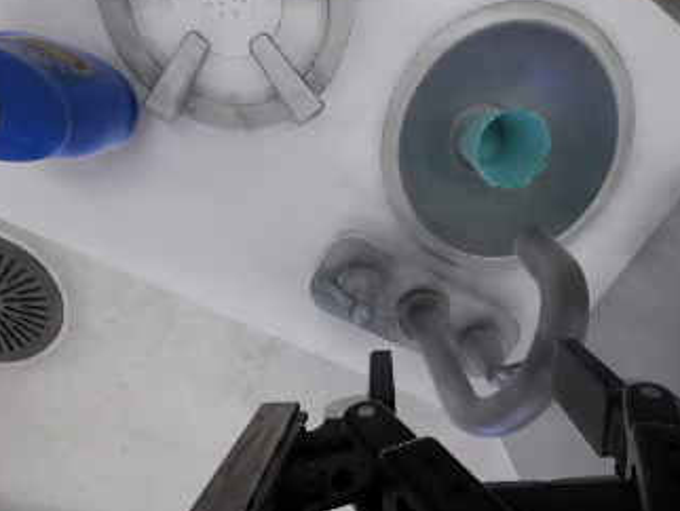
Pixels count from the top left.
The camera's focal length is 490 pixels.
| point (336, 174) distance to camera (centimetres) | 32 |
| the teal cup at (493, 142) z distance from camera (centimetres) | 37 |
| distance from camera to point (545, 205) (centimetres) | 36 |
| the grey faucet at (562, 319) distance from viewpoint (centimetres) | 19 |
